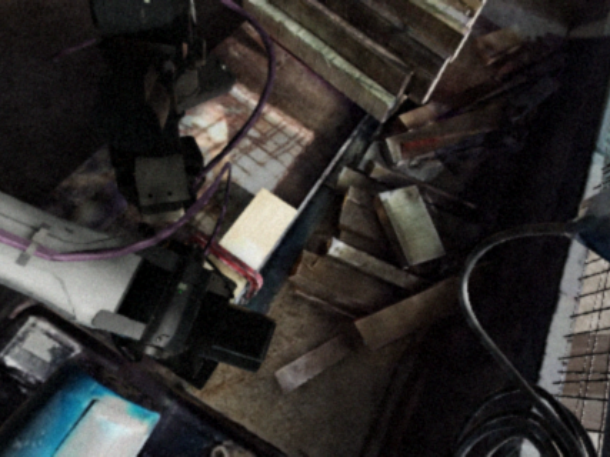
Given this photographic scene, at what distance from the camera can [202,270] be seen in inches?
11.40

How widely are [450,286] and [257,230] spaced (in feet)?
1.02

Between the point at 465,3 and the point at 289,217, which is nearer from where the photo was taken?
the point at 289,217

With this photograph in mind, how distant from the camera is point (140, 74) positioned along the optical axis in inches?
12.50

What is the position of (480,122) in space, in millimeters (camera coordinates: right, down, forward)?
(385, -232, 779)

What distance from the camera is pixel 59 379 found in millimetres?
307

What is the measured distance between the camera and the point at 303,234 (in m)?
0.64

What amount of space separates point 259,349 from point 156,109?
23.6 centimetres

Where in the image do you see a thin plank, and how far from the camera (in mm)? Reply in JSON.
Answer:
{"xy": [423, 56], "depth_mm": 615}

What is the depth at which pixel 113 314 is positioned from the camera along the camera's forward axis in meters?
0.24

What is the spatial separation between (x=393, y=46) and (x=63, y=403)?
0.68 m

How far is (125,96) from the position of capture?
0.32 meters

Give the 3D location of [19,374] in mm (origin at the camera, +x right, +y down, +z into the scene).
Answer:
(-371, 191, 489)

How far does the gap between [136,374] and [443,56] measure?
0.68m

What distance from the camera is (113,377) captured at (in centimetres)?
35.8

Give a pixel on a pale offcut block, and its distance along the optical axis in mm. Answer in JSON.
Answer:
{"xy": [412, 219], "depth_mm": 602}

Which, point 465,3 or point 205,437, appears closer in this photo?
point 205,437

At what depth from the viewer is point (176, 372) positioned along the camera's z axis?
0.42 metres

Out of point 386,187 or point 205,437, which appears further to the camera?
point 386,187

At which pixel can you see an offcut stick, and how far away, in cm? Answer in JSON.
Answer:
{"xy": [382, 269], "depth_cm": 57.0}
